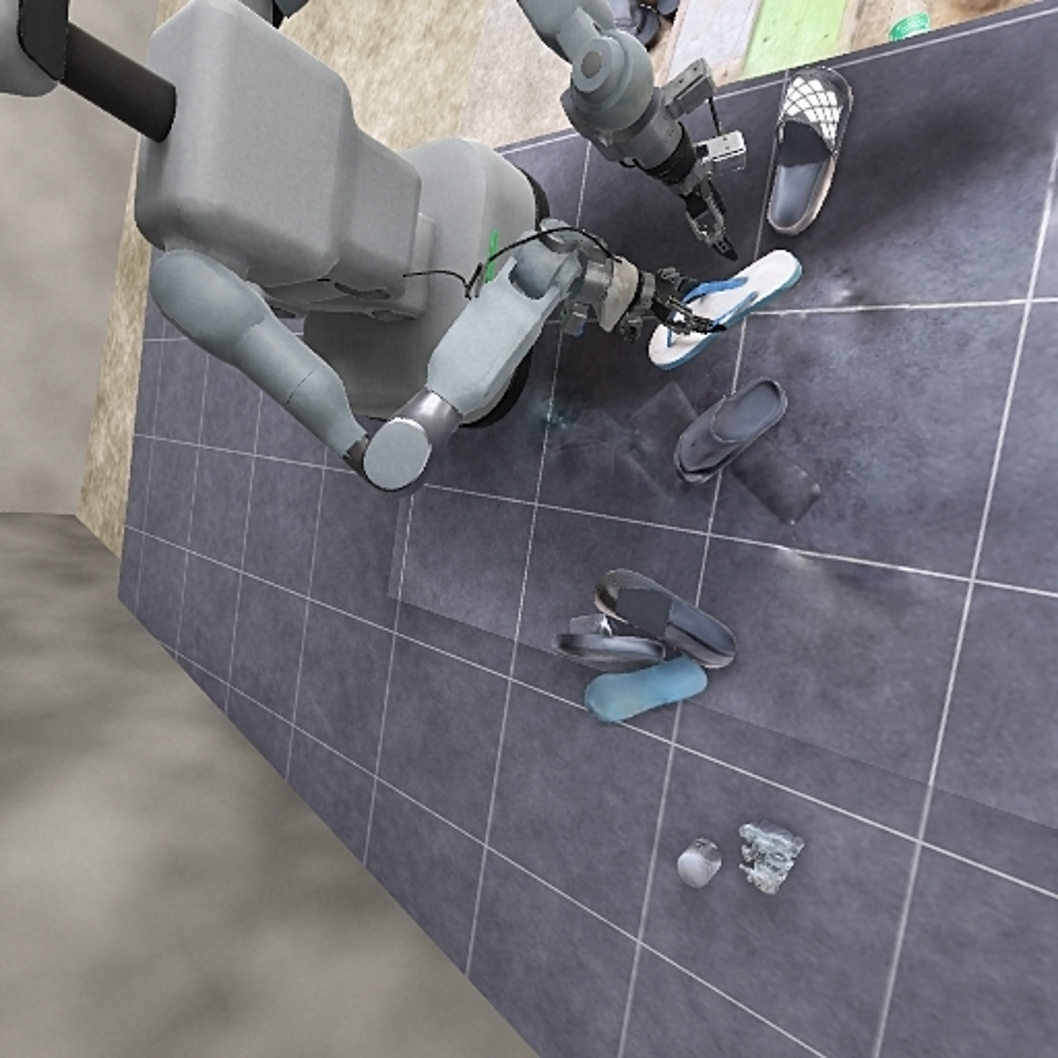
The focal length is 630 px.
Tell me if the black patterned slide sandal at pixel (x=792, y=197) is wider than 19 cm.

Nope.

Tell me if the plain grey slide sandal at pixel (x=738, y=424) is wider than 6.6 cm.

Yep.

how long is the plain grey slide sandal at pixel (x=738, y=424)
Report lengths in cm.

23.3

